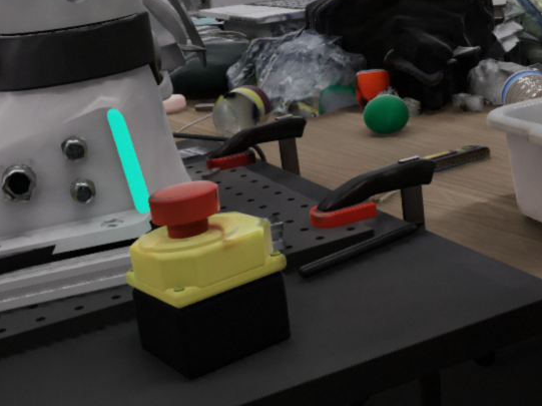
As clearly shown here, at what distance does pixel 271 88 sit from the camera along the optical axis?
1.43m

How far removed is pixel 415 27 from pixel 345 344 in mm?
871

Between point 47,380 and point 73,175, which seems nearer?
point 47,380

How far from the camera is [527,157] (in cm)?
79.2

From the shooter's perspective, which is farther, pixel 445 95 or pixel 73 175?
pixel 445 95

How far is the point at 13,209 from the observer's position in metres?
0.65

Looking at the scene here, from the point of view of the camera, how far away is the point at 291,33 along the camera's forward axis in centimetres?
161.1

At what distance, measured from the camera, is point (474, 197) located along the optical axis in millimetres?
912

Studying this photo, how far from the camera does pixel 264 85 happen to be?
4.772 feet

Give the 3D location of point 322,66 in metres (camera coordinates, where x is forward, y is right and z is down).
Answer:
(1.385, 0.074, -0.198)

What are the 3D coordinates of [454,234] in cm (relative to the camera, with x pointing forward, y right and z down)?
(82.4, 15.8, 2.7)

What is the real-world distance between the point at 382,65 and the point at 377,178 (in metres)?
0.70

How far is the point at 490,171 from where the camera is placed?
0.99m

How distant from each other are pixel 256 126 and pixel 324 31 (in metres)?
0.57

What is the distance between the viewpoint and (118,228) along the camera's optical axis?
2.115 ft

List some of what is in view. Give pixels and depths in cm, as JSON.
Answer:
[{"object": "stop button", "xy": [207, 327], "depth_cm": 52.1}]

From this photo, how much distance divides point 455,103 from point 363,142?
173 mm

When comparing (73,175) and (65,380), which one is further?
(73,175)
